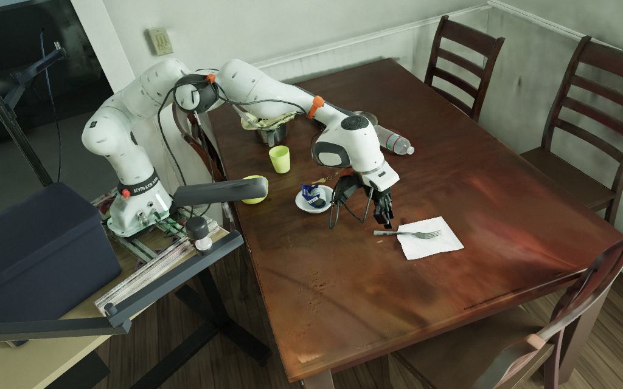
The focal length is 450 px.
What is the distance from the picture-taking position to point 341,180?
49.88 inches

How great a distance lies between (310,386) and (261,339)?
2.957 ft

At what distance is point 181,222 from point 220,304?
0.692 meters

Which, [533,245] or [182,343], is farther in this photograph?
[182,343]

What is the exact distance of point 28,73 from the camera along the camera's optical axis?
59.18 inches

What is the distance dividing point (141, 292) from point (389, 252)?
730 mm

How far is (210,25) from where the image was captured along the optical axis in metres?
2.016

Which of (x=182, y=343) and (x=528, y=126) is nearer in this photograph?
(x=182, y=343)

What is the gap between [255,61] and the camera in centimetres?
217.4

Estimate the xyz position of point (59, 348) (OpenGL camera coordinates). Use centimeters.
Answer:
(-66.8, -41.0, -118.8)

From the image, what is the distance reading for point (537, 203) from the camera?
1382 mm

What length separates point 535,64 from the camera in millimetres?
2179

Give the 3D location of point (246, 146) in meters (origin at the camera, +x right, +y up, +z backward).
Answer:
(-0.274, 0.200, -1.874)

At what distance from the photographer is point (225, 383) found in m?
1.882

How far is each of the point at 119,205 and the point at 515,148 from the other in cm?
210.2

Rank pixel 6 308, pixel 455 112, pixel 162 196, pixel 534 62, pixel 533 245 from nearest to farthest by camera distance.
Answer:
1. pixel 6 308
2. pixel 533 245
3. pixel 162 196
4. pixel 455 112
5. pixel 534 62

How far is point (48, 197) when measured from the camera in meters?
1.328
